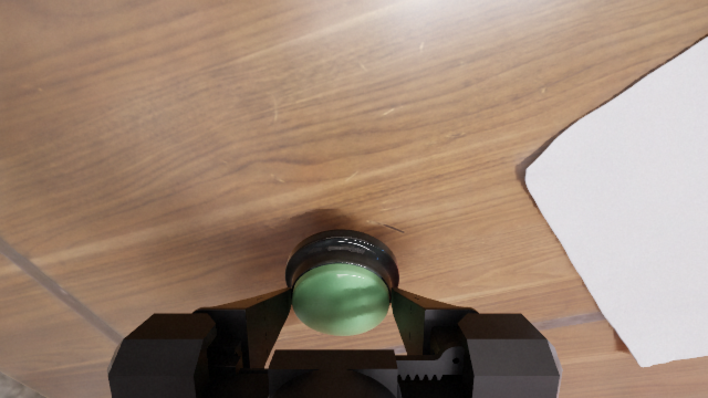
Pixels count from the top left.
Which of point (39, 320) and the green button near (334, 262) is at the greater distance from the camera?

Point (39, 320)

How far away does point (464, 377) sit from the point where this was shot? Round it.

12cm

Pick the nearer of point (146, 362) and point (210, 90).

Point (146, 362)

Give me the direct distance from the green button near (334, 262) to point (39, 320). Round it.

42cm

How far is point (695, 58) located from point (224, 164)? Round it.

34cm

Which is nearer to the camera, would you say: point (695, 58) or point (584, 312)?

Point (695, 58)

